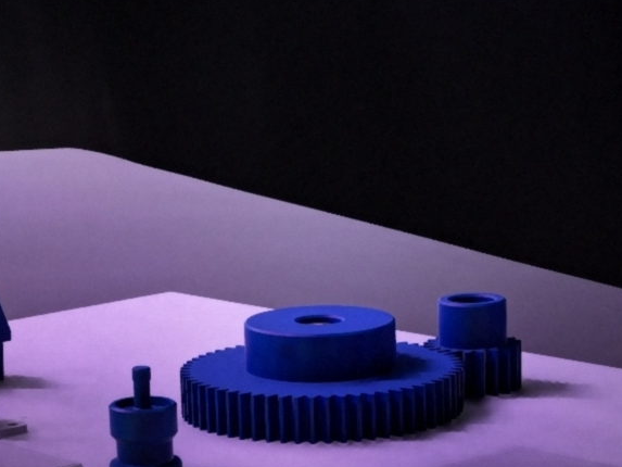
Q: farther from camera: the point at (382, 352) than the point at (598, 354)?
A: no
Q: How far is the small blue stepped cylinder near (141, 453) from where the picture was taken?
A: approx. 17.4 inches
Q: I'd like the distance from the camera to the point at (140, 189).
A: approx. 36.7 inches
